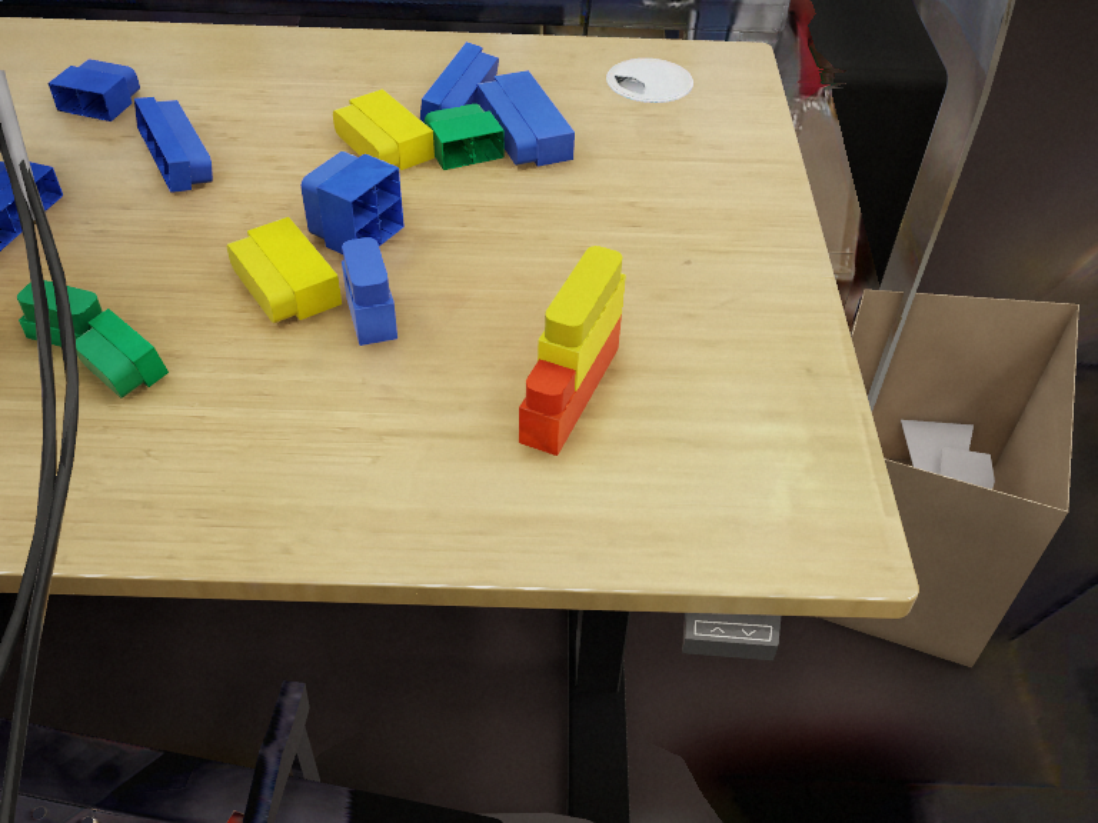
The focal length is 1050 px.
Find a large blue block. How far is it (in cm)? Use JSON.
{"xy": [359, 183], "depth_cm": 87.6}
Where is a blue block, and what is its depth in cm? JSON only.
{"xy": [528, 105], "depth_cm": 103.2}
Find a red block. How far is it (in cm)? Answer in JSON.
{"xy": [536, 412], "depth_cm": 73.3}
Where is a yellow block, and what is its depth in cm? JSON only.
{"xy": [386, 135], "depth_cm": 99.0}
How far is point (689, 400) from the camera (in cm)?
79.8
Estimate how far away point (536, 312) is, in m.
0.865
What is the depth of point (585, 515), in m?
0.719
